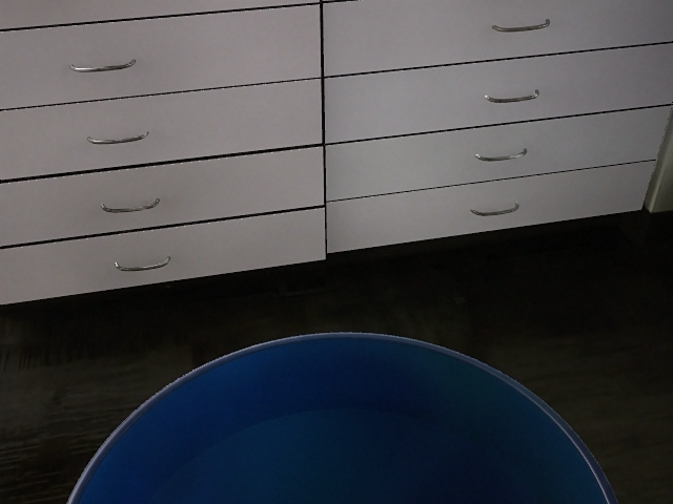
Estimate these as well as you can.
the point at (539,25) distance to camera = 1.46 m
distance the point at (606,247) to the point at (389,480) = 1.88 m
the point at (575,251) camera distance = 1.90 m
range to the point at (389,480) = 0.15 m
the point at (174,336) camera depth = 1.68 m
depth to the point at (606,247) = 1.91 m
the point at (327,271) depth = 1.85 m
